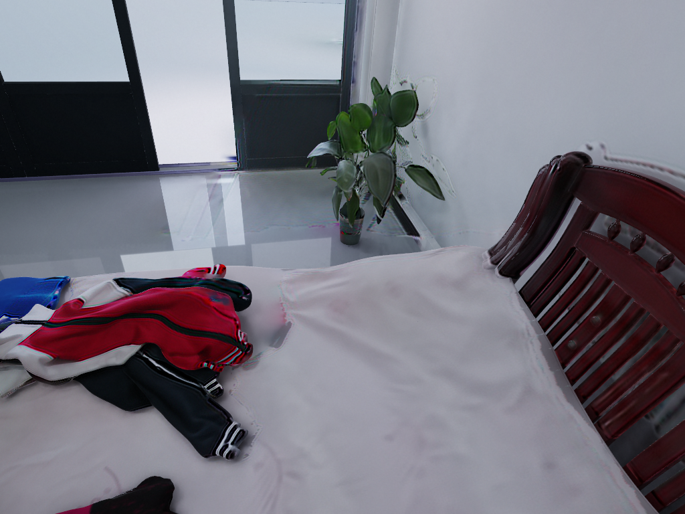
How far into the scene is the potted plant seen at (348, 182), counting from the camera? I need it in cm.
183.4
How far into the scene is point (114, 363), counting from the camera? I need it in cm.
96.0
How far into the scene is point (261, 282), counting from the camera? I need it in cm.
128.0
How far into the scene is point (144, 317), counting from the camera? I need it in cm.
100.7
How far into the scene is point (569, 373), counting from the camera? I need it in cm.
111.1
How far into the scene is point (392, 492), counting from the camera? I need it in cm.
83.9
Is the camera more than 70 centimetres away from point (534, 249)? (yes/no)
yes
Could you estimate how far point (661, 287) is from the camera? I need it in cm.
93.6
